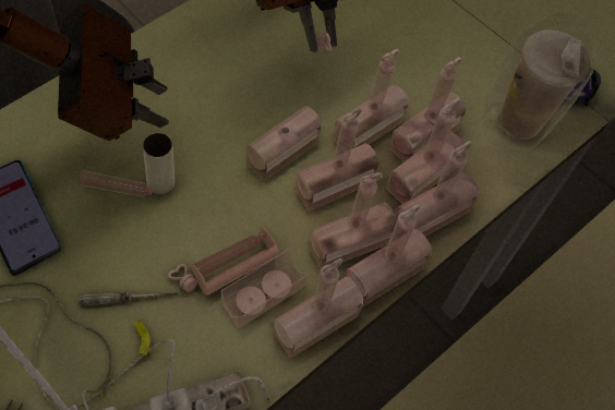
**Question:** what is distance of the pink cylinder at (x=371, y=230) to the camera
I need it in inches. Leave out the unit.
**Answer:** 44.8

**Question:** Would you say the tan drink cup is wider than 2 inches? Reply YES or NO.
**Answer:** YES

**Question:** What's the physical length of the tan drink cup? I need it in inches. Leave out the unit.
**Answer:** 8.9

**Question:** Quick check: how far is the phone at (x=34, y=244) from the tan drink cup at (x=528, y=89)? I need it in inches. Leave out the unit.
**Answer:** 28.0

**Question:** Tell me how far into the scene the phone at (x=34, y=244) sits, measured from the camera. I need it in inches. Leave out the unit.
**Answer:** 46.1

